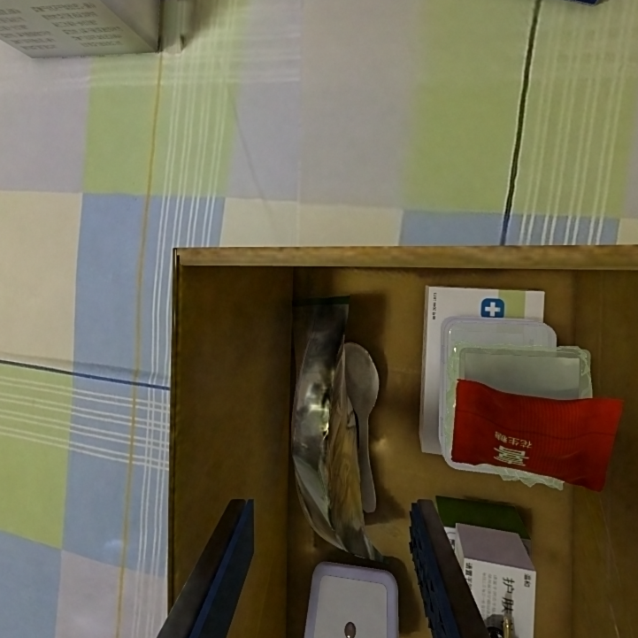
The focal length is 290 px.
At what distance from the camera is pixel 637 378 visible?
0.451 feet

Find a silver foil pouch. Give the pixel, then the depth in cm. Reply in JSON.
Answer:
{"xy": [311, 434], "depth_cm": 17.7}

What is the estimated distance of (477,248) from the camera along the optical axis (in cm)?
8.6

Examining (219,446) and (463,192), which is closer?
(219,446)

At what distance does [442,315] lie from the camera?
7.34 inches

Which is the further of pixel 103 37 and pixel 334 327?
pixel 103 37

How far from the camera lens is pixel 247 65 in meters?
0.221

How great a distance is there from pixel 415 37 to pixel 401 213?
13.3cm

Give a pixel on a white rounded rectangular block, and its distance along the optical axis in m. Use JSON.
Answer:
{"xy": [363, 626], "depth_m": 0.224}

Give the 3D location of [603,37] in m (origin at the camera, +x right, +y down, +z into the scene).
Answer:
(0.198, -0.195, 0.152)

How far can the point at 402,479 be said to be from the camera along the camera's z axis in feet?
0.782

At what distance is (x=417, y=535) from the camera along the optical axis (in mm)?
106

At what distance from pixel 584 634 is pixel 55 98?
0.593 metres

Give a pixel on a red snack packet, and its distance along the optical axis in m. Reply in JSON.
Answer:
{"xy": [557, 429], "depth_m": 0.121}

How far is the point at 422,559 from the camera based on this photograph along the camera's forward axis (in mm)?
99

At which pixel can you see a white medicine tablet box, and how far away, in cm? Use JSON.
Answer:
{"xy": [435, 311], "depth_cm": 18.7}

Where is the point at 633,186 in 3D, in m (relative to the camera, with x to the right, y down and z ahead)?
(0.216, -0.092, 0.163)

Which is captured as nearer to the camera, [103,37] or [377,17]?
[377,17]

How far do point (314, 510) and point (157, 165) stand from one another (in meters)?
0.295

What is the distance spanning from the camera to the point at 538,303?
0.555 feet

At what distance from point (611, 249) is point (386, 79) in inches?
8.13
